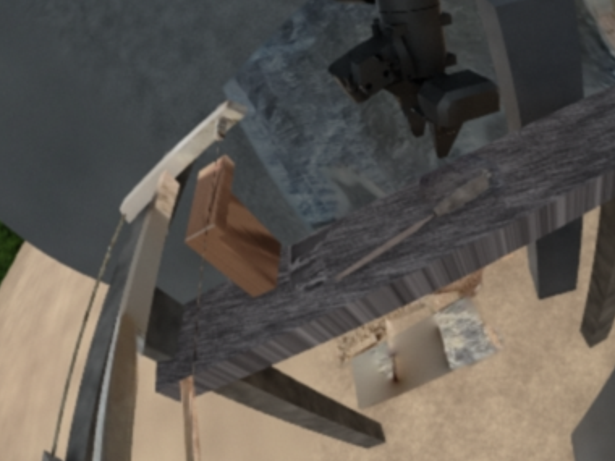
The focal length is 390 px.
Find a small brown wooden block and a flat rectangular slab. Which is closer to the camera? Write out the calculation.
Small brown wooden block: pixel (241, 230), depth ≈ 51.7 cm
Flat rectangular slab: pixel (442, 329), depth ≈ 129.2 cm
Depths: 51.7 < 129.2
Closer: small brown wooden block
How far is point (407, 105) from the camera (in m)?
0.395
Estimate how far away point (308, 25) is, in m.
0.751
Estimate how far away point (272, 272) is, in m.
0.564
